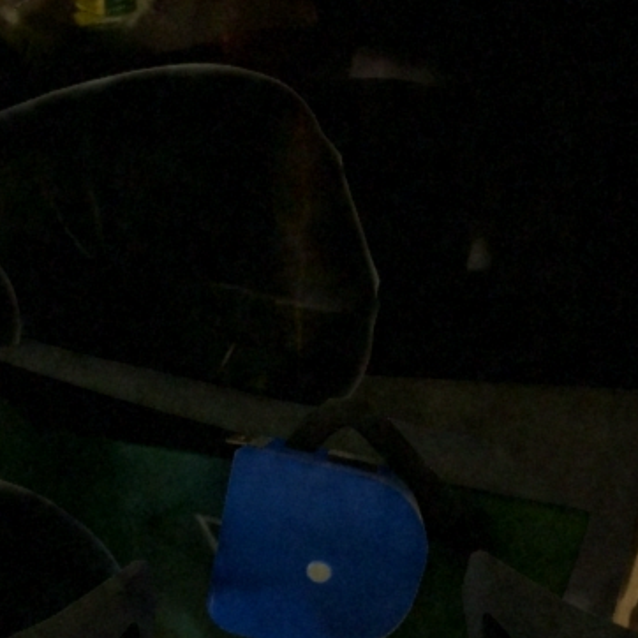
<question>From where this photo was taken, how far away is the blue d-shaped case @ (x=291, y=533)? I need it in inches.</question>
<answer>The camera is 4.9 in from the blue d-shaped case @ (x=291, y=533).</answer>
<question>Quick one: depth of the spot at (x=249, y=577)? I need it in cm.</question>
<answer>I'd estimate 12.5 cm.</answer>
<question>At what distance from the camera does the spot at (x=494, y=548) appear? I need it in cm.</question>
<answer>That's 14.1 cm.</answer>
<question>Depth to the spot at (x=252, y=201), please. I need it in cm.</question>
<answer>Approximately 20.8 cm.</answer>
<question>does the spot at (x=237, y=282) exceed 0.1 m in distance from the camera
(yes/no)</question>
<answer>yes</answer>
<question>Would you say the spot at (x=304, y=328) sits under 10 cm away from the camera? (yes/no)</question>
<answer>no</answer>
